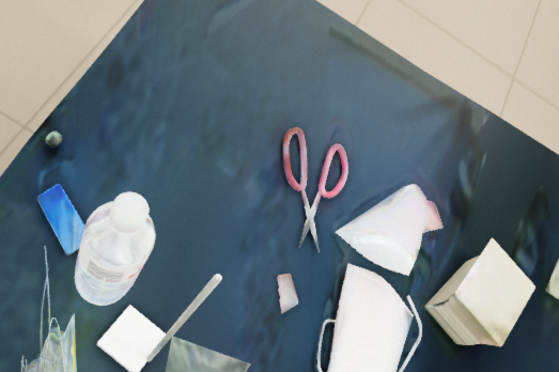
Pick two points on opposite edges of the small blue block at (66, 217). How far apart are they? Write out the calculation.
Actual span ≈ 3.3 cm
Edge pixels: (51, 226), (76, 212)
Apparent span = √((76 - 51)² + (226 - 212)²) = 29 px
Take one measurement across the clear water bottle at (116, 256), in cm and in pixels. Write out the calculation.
Actual span ≈ 6.3 cm
Edge pixels: (80, 243), (142, 267)
Apparent span = √((142 - 80)² + (267 - 243)²) = 66 px
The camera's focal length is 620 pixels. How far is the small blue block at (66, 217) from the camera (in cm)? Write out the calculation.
Distance from the camera = focal length × actual span / apparent span = 620 × 3.3 / 29 = 70.6 cm
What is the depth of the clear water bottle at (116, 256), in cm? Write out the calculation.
Distance from the camera = focal length × actual span / apparent span = 620 × 6.3 / 66 = 59.2 cm
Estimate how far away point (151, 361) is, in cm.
69.8
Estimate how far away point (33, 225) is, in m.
0.713
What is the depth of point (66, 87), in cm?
163.8
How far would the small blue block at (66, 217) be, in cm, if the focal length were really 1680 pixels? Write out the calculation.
Distance from the camera = focal length × actual span / apparent span = 1680 × 3.3 / 29 = 191.2 cm
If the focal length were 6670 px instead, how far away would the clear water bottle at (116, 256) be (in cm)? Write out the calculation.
Distance from the camera = focal length × actual span / apparent span = 6670 × 6.3 / 66 = 636.7 cm
